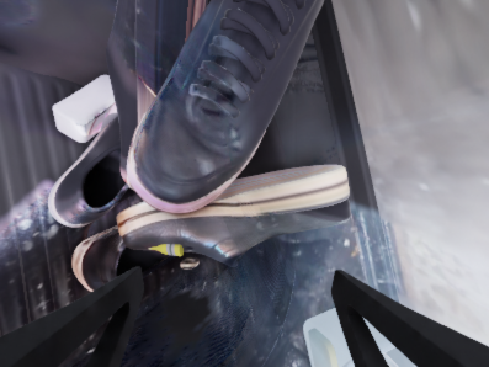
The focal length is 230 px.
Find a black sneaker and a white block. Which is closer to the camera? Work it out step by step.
Black sneaker: at (243, 49), depth ~ 14.5 cm
White block: at (96, 112), depth ~ 29.2 cm
Comparison: 14.5 < 29.2
Closer: black sneaker
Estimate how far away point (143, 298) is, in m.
0.337
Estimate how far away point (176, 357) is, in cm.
25.3
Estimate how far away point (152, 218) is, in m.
0.218
